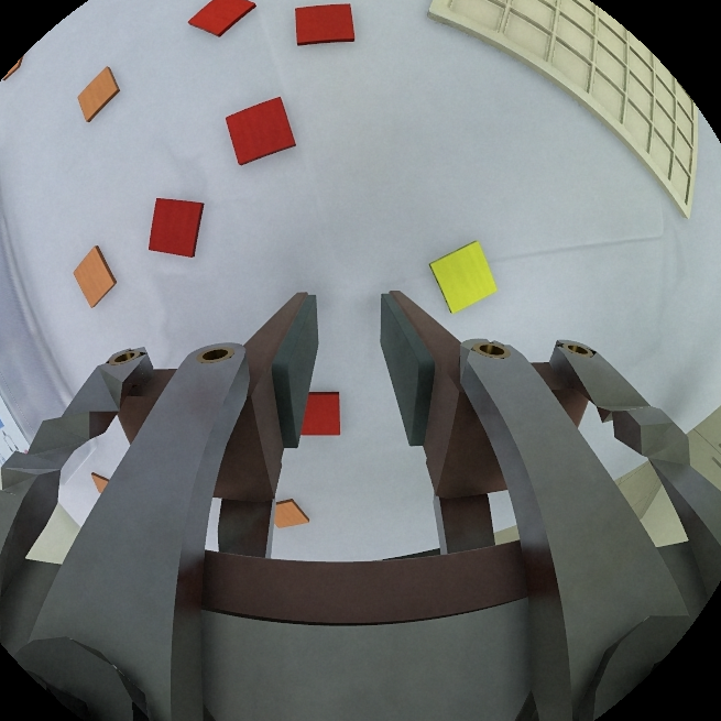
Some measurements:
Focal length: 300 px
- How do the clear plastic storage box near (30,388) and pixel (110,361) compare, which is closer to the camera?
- Pixel (110,361)
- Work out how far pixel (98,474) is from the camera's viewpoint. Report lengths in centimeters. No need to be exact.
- 18 centimeters
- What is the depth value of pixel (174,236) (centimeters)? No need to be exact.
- 11 centimeters
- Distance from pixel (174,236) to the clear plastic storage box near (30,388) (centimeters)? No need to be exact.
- 14 centimeters
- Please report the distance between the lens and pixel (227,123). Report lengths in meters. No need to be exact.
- 0.09 meters
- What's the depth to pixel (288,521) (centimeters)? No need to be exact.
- 19 centimeters
